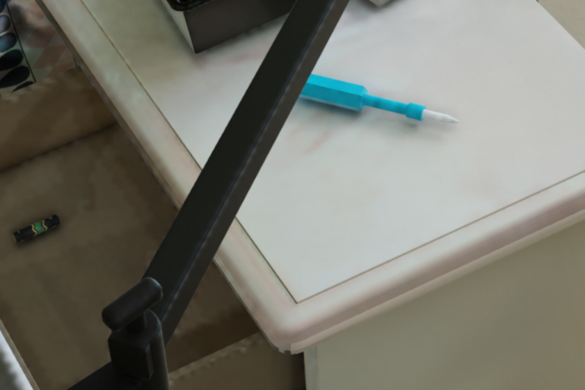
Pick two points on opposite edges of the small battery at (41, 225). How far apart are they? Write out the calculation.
Real size: about 4.4 cm
Endpoints: (14, 238), (59, 218)
Apparent size = sqrt((59 - 14)^2 + (238 - 218)^2) = 49 px
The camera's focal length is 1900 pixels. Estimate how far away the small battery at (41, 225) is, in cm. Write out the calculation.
Distance = focal length * real size / apparent size = 1900 * 4.4 / 49 = 170.6 cm
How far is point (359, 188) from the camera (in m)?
1.466
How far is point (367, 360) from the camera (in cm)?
146.5
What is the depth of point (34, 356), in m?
1.576
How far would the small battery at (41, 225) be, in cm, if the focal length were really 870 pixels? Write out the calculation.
Distance = focal length * real size / apparent size = 870 * 4.4 / 49 = 78.1 cm
